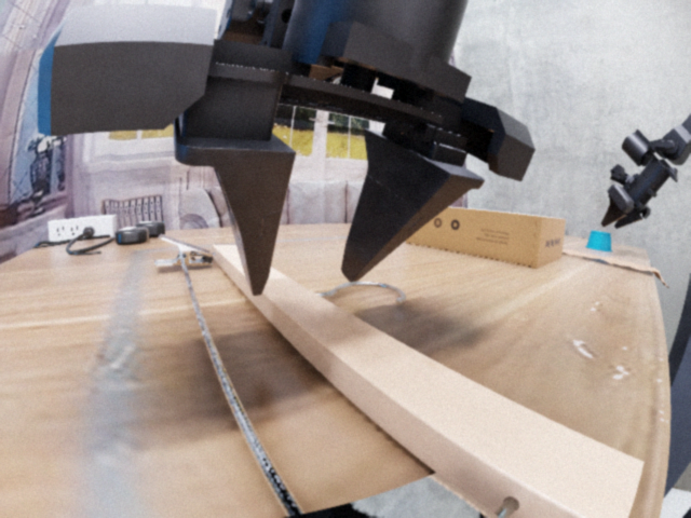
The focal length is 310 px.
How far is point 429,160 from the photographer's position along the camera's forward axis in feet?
0.378

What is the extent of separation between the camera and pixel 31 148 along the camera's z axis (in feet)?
1.186

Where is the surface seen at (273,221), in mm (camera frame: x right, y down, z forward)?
(-21, -11, 90)

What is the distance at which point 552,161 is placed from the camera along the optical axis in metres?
0.964

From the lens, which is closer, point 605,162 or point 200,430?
point 200,430

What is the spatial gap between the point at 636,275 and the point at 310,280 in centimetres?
43.1

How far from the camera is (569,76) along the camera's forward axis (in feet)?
2.689

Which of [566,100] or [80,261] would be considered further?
[566,100]

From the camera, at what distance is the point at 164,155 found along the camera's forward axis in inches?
21.05

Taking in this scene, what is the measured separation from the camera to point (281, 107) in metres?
0.641

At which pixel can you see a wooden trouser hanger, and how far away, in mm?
(381,373), 86 mm

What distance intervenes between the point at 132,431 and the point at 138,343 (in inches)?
2.45

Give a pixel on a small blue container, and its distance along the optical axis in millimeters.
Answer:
(598, 240), 549 millimeters

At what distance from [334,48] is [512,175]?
0.333 feet

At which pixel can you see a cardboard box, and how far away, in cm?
(501, 243), 34.7 cm

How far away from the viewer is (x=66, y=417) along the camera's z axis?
0.060m

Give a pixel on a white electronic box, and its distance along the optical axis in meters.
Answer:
(79, 230), 0.421 meters

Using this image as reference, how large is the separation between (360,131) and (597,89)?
928 millimetres

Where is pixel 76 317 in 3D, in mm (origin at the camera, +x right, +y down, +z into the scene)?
(-157, 34, 130)

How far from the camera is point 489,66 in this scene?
1.099 m

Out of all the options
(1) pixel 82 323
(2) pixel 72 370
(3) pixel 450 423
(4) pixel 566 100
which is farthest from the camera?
(4) pixel 566 100
